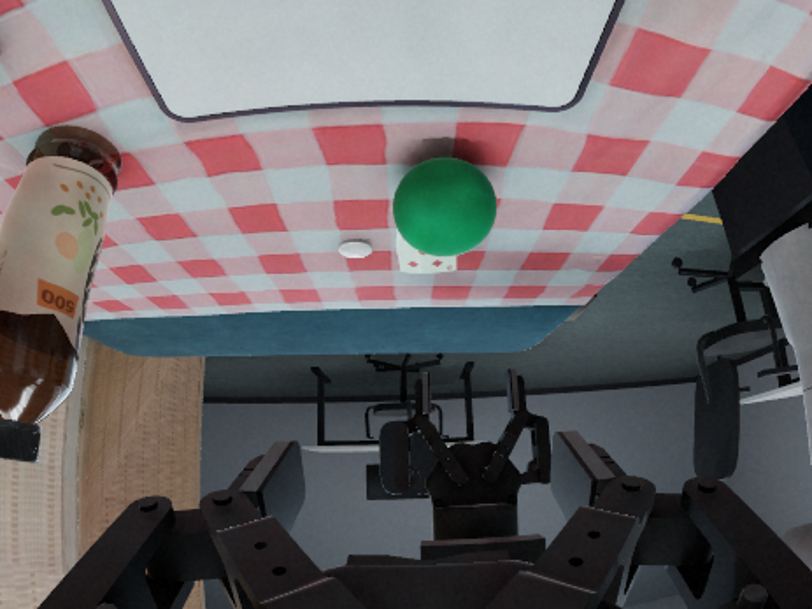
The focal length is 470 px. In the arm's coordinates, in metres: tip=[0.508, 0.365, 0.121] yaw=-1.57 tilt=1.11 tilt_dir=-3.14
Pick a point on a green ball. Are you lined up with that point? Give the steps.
Green ball: at (425, 206)
Where the gripper would land if lowered straight down: (410, 68)
Offset right in the picture: about 0.004 m
Offset up in the picture: about -0.065 m
Picture right, in the arm's axes = (cos(yaw), sin(yaw)) = (cos(-1.57), sin(-1.57)) = (0.001, -1.000)
Picture up, in the arm's axes = (-sin(yaw), cos(yaw)) = (1.000, 0.001)
Move = offset right * picture right + offset up * picture up = 0.004 * (0.001, -1.000) + (-0.065) * (1.000, 0.001) = (-0.065, -0.004) m
Goal = tip + move = (0.508, 0.365) + (-0.065, -0.004) = (0.443, 0.361) m
Distance to move = sqrt((-0.065)^2 + (-0.004)^2) = 0.065 m
Lined up (within 0.02 m)? 0.065 >= 0.02, so no
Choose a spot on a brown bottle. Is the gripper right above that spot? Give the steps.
Brown bottle: at (72, 211)
Where the gripper would land if lowered straight down: (410, 68)
Offset right in the picture: about -0.184 m
Offset up in the picture: about -0.010 m
Picture right, in the arm's axes = (cos(yaw), sin(yaw)) = (cos(-1.57), sin(-1.57)) = (0.001, -1.000)
Picture up, in the arm's axes = (-sin(yaw), cos(yaw)) = (1.000, 0.001)
Move = offset right * picture right + offset up * picture up = -0.184 * (0.001, -1.000) + (-0.010) * (1.000, 0.001) = (-0.010, 0.184) m
Goal = tip + move = (0.508, 0.365) + (-0.010, 0.184) = (0.498, 0.549) m
Distance to move = sqrt((-0.010)^2 + 0.184^2) = 0.184 m
Lined up (within 0.02 m)? 0.184 >= 0.02, so no
